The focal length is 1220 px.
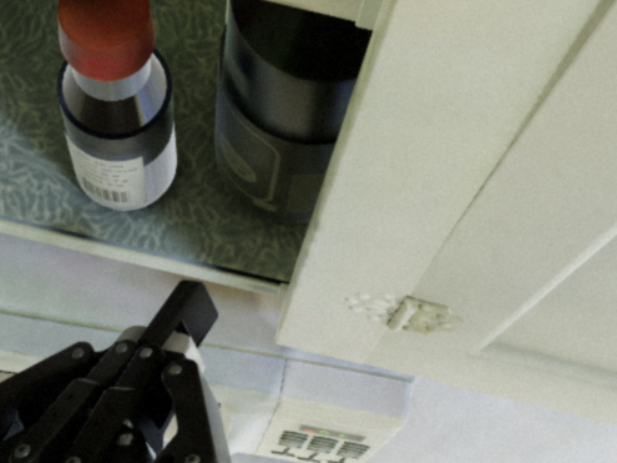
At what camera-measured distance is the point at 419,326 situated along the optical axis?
1.653 feet

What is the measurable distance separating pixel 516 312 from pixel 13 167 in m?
0.265

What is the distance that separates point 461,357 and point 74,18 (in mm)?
229

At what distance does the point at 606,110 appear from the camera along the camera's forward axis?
285 millimetres

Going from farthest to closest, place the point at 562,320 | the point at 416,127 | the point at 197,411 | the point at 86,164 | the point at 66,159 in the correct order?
the point at 66,159 → the point at 86,164 → the point at 562,320 → the point at 197,411 → the point at 416,127

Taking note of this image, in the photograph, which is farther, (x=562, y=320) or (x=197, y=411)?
(x=562, y=320)

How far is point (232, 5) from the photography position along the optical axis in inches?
17.61

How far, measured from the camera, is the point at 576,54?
264 millimetres

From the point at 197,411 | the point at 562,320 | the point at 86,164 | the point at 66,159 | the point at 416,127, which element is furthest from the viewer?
the point at 66,159

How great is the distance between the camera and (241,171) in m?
0.555

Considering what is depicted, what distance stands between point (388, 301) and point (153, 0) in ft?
0.767

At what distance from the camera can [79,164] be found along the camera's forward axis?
54.6cm

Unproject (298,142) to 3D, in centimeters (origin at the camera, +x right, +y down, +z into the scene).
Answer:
(-0.4, -3.6, 49.9)

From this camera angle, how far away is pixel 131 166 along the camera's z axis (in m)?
0.530

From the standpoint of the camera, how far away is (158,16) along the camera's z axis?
0.623 meters

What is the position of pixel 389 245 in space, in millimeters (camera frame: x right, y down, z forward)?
(27, 5, 416)

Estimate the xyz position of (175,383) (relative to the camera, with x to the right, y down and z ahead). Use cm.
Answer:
(-4.9, 5.6, 44.8)

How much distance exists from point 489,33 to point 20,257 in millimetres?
460

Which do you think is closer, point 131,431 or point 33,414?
point 131,431

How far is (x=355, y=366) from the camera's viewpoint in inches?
26.81

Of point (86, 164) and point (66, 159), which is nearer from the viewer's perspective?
point (86, 164)

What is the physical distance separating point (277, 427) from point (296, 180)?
25.0 centimetres

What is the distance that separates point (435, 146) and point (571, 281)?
123 millimetres
